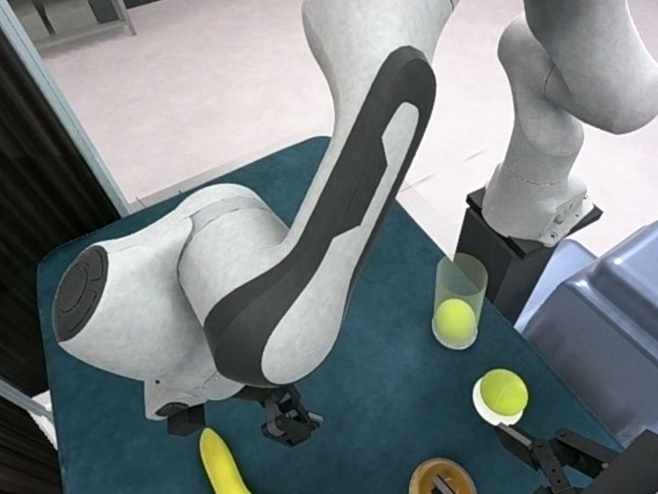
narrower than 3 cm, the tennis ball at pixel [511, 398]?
Nope
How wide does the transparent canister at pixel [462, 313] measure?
6.8 cm
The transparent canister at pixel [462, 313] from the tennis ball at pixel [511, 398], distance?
12.7 cm
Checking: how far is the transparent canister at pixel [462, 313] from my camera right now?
63.9 cm
